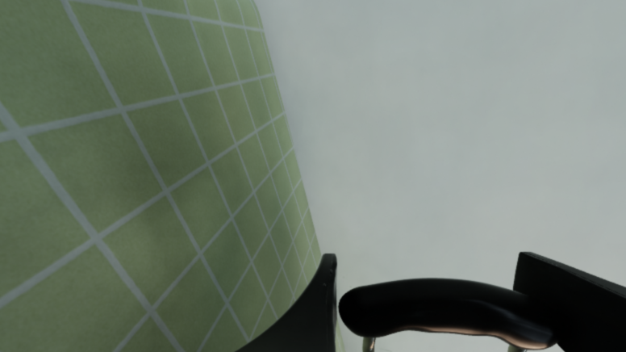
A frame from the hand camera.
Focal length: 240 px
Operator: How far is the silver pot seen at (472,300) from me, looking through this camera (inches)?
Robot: 3.2 inches
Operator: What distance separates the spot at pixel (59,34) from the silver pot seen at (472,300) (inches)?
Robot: 7.5 inches
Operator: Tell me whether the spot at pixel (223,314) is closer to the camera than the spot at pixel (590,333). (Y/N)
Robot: N
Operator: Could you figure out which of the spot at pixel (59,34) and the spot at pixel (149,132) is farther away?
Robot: The spot at pixel (149,132)
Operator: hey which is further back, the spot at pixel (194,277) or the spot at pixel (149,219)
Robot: The spot at pixel (194,277)
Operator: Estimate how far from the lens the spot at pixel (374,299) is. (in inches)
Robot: 3.5 inches
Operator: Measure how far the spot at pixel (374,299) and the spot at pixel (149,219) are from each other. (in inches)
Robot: 4.7 inches
